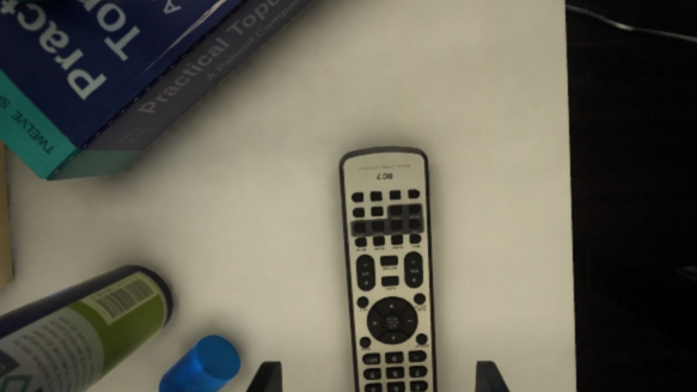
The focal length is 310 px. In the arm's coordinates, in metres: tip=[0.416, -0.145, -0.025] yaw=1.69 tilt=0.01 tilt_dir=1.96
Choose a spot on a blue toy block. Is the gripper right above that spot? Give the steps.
Blue toy block: at (189, 372)
Where the gripper would land: (378, 308)
Error right in the picture ≈ -0.108 m
Error up in the picture ≈ -0.035 m
Picture right, in the arm's axes = (cos(yaw), sin(yaw)) = (cos(1.69), sin(1.69)) = (-0.119, 0.993)
Picture up, in the arm's axes = (-sin(yaw), cos(yaw)) = (-0.993, -0.119)
Move = error right × picture right + error up × picture up = -0.108 × (-0.119, 0.993) + (-0.035) × (-0.993, -0.119) = (0.048, -0.103) m
Goal = tip + move = (0.416, -0.145) + (0.048, -0.103) = (0.464, -0.248) m
Distance to move = √(0.048² + (-0.103)²) = 0.114 m
Lined up (within 0.02 m)? 0.114 ≥ 0.02, so no
